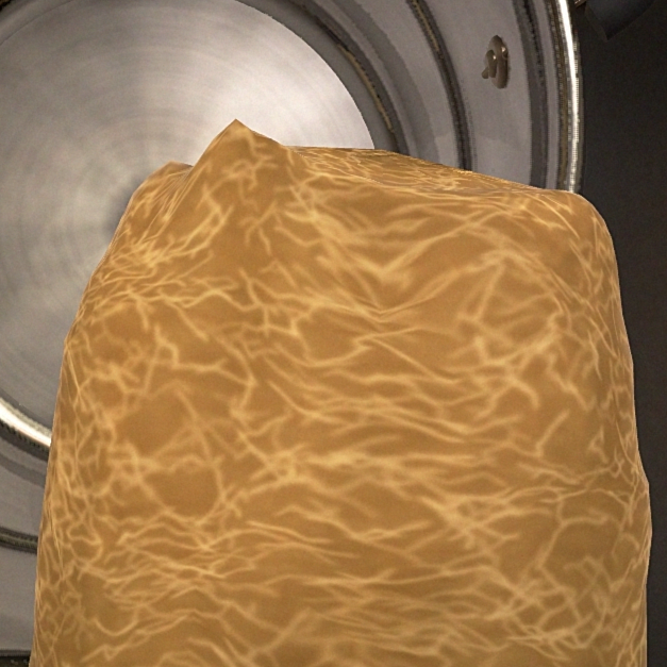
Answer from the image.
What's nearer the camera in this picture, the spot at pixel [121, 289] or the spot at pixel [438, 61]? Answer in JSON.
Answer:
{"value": "spot at pixel [121, 289]"}
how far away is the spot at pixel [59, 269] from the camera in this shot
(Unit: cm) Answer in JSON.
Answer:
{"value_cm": 32.9}
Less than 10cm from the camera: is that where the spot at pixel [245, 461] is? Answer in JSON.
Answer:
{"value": true}
